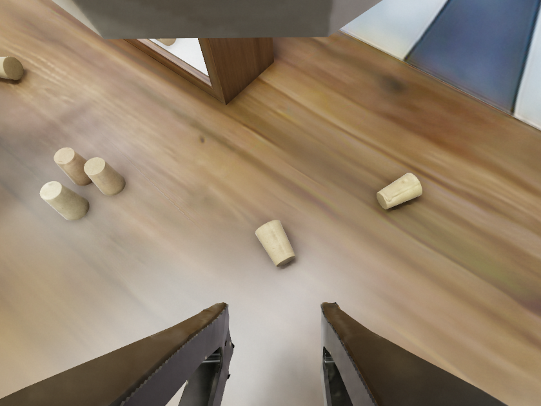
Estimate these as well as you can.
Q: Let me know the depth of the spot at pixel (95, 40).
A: 38.2 centimeters
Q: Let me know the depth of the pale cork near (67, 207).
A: 27.2 centimeters
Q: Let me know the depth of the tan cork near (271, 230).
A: 25.1 centimeters
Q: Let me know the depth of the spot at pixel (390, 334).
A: 23.2 centimeters
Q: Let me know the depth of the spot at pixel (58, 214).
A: 29.0 centimeters
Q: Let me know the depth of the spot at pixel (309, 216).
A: 27.5 centimeters
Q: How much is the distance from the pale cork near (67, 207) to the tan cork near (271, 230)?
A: 15.8 centimeters
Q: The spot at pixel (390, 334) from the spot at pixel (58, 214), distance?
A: 27.5 centimeters
